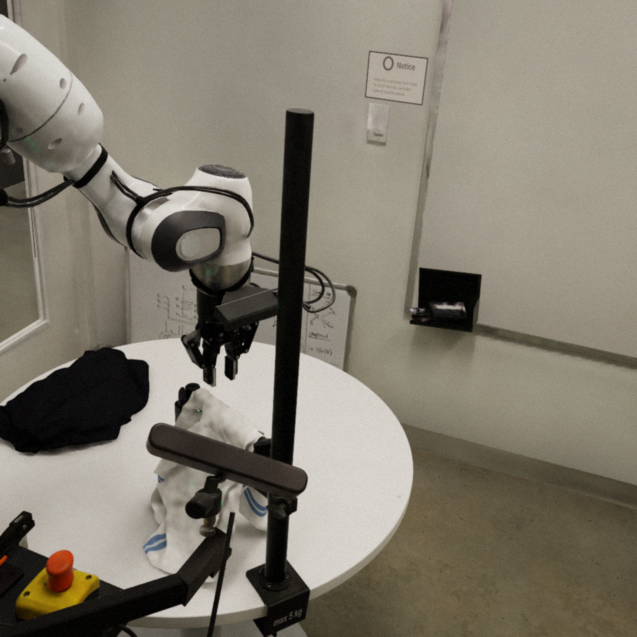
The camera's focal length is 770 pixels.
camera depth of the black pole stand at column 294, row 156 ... 0.94 m
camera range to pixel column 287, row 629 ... 2.05 m
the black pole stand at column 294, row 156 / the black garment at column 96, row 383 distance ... 0.91 m
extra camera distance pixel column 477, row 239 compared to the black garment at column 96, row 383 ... 0.76 m
